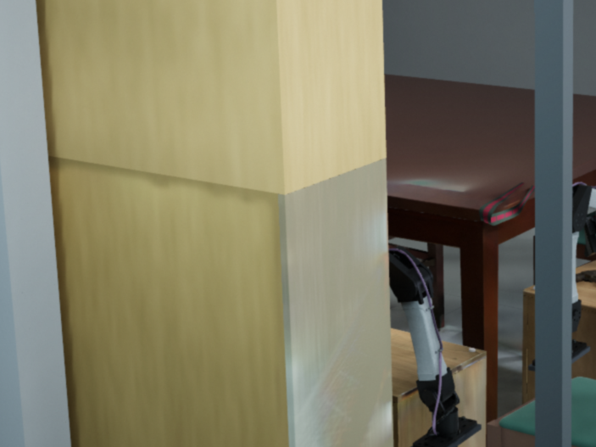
1. Which is nearer to the camera, would you say: the hammer located at 594,277 or the surface at 545,267?
The surface at 545,267
2. From where this photo was taken, how far away is the surface at 463,142? Round it.
5.5 m
3. distance camera the striped strap located at 487,218
Round it.
4.7 m
4. Which one is more in the foreground, the surface at 503,114 or the surface at 479,217?
The surface at 479,217
5. Distance, the hammer located at 594,277 to the striped strap located at 487,218? Round it.
0.5 m
6. The surface at 545,267 and the surface at 479,217: distance? Round it.
1.7 m
7. distance camera the surface at 544,12
Round it.
2.9 m
8. I'd like the distance from the camera to the surface at 573,335. Round it.
4.9 m
